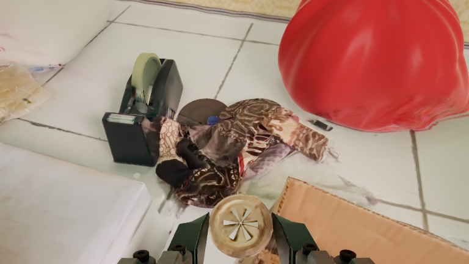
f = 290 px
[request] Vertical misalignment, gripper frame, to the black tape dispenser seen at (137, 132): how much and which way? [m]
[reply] up: 0.033
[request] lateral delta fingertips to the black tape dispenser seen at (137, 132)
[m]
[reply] left: 0.122
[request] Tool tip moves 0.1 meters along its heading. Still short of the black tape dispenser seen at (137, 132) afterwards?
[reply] yes
